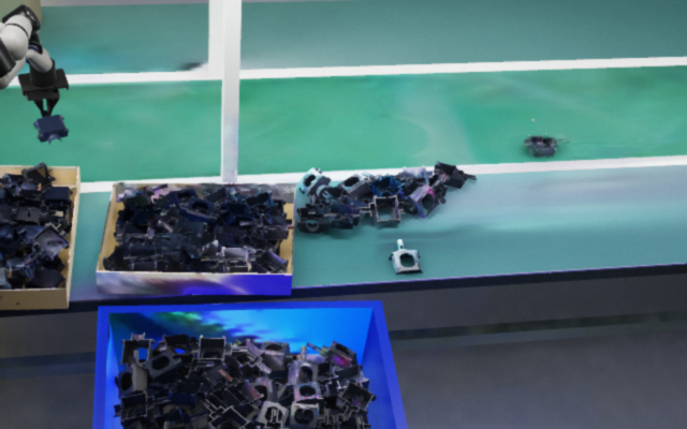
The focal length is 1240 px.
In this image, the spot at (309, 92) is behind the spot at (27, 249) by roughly 0.66 m.
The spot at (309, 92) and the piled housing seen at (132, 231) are 0.80 m apart.
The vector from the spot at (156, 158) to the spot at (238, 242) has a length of 0.46 m.
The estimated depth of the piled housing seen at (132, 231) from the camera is 2.73 m.
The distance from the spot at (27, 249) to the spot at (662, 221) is 1.49 m.
